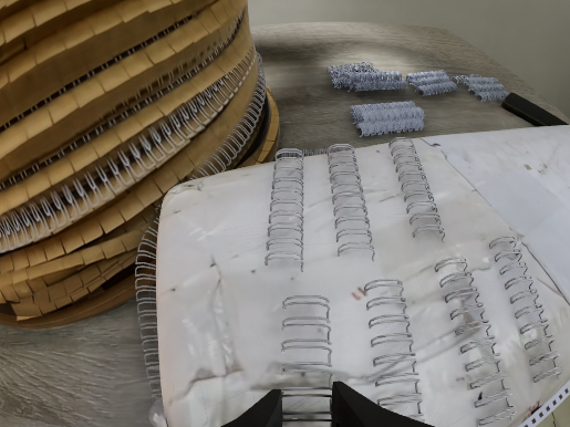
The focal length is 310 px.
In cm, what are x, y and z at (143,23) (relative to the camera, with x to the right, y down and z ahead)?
(-8.1, -10.6, 13.9)

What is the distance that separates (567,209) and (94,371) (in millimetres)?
362

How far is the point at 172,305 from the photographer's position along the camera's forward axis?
0.133 m

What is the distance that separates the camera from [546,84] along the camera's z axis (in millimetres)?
1178

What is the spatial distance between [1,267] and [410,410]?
266mm

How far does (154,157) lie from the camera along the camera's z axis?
7.63 inches

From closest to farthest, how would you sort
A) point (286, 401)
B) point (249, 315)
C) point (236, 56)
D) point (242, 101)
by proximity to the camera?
point (286, 401) < point (249, 315) < point (236, 56) < point (242, 101)

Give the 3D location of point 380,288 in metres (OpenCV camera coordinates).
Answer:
(0.043, 0.034, 0.134)

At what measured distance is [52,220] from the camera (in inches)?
6.35

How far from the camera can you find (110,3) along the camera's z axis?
0.382ft

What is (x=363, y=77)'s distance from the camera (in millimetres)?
401

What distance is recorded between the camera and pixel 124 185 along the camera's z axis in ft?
0.606

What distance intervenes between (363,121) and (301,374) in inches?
12.26

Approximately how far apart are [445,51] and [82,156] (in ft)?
2.323

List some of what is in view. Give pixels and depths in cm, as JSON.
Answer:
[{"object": "black rectangular block", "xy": [531, 116], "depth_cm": 36.4}]

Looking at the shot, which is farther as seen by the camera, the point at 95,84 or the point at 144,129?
the point at 144,129

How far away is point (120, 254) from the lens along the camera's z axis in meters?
0.200

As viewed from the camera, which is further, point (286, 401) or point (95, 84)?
point (95, 84)
